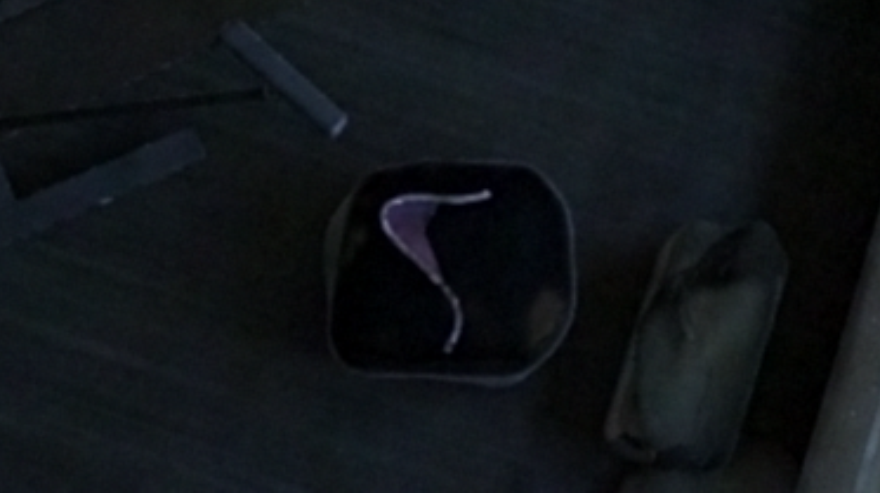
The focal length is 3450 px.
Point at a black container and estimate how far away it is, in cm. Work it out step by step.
Pixel: (418, 305)
Edges: (323, 267), (575, 276)
Span in the image = √((575 − 323)² + (276 − 267)²) = 252 px
Actual span ≈ 37.2 cm
Depth = focal length × actual span / span in the image = 3450 × 37.2 / 252 = 509.3 cm
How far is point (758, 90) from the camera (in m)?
5.18
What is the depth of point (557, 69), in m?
5.19
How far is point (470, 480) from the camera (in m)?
5.07
